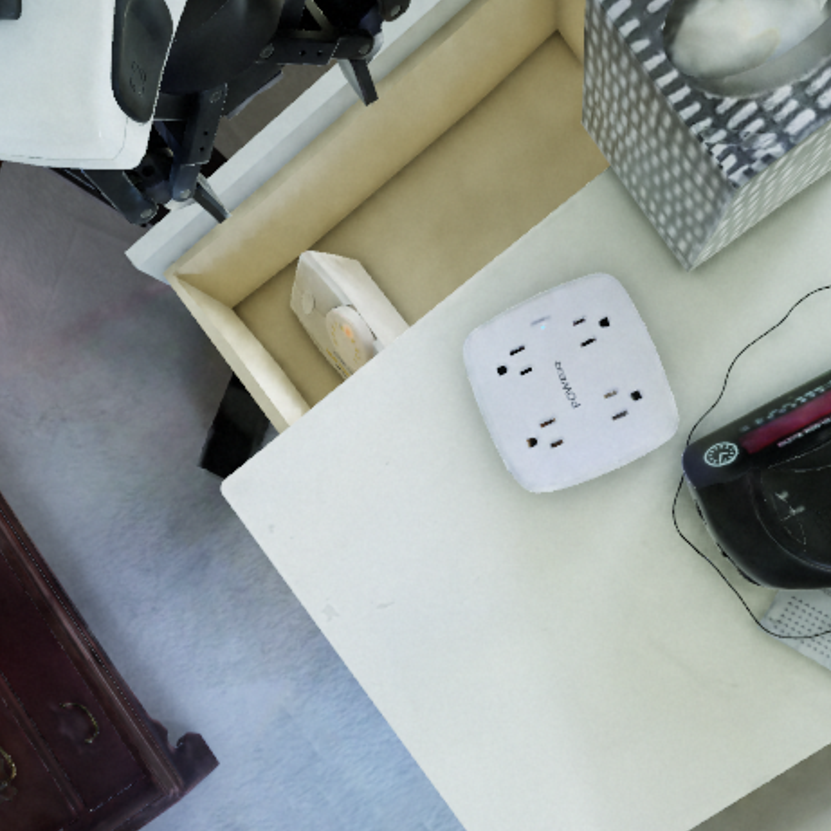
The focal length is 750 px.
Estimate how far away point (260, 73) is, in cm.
30.1
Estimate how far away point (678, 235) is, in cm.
42.4
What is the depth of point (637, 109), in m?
0.362
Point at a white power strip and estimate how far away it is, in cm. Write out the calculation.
Position in the image: (557, 379)
Edges: (532, 297), (607, 471)
Apparent size = √((607 − 532)² + (471 − 297)²) = 189 px
Physical size ≈ 10.8 cm
Depth = focal length × physical size ÷ apparent size = 750 × 10.8 ÷ 189 = 42.9 cm
